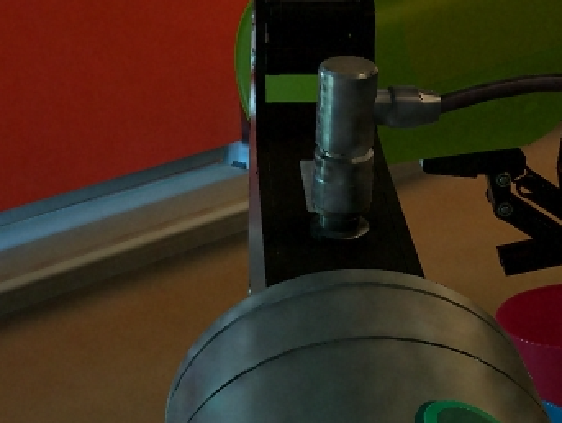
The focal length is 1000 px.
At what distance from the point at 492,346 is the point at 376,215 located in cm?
4.1

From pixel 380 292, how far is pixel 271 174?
0.052m

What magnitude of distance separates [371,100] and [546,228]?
0.655ft

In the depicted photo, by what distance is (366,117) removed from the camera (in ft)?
0.511

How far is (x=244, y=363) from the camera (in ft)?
0.442

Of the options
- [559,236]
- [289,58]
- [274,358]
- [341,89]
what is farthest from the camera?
[559,236]

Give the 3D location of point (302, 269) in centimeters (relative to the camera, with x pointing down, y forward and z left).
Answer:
(0.9, 15.9, -0.3)

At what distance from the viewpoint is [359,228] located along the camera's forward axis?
0.167 meters

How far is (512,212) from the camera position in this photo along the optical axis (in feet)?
1.112

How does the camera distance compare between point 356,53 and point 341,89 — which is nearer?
point 341,89

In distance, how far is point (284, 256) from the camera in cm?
16.2

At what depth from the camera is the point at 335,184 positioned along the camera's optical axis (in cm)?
16.0

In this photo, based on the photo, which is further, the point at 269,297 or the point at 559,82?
the point at 559,82

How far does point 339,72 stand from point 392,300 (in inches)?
1.42

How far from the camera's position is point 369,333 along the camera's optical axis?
0.435ft

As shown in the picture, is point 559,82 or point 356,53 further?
point 356,53

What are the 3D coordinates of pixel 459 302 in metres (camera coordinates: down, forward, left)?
(0.013, 0.146, -0.025)

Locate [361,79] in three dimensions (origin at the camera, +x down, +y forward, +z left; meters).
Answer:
(-0.020, 0.152, -0.012)

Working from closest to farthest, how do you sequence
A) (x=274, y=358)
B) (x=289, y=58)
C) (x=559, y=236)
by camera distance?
(x=274, y=358) < (x=289, y=58) < (x=559, y=236)

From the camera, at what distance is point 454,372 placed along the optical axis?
12.8 cm

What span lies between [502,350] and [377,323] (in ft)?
0.066

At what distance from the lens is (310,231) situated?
6.64 inches

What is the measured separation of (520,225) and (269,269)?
0.198 m
